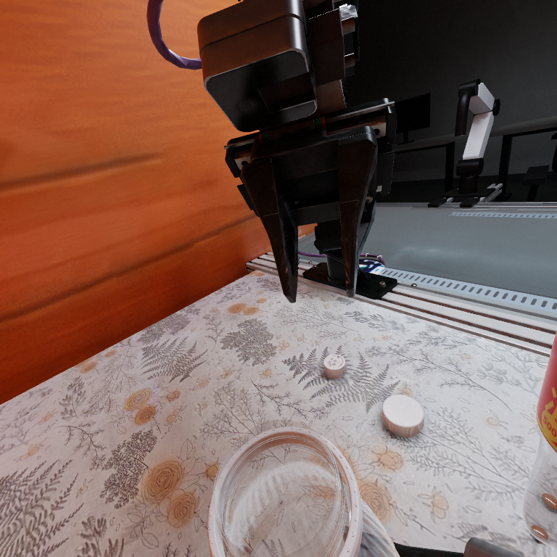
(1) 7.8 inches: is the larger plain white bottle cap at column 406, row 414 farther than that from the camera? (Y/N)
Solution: Y
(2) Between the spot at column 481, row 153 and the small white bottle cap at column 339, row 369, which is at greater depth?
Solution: I think the spot at column 481, row 153.
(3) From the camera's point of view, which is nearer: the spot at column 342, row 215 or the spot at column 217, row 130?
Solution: It looks like the spot at column 342, row 215 is nearer.
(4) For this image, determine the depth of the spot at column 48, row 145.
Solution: The spot at column 48, row 145 sits about 18.7 inches away.
